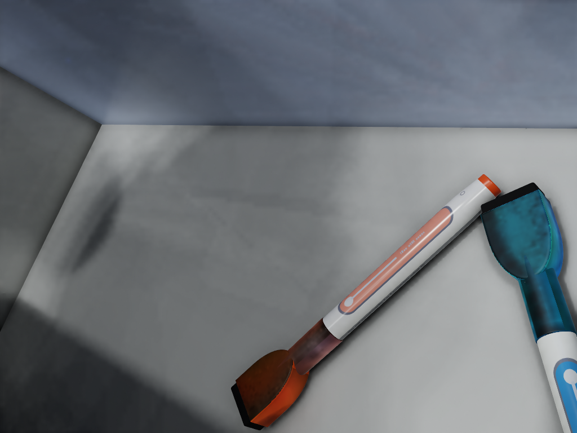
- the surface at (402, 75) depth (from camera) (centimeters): 20.3
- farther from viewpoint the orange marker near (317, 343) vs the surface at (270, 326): surface at (270, 326)
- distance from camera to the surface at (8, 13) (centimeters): 29.2
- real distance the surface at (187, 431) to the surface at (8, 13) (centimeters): 20.9
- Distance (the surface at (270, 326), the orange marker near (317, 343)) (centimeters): 3.8
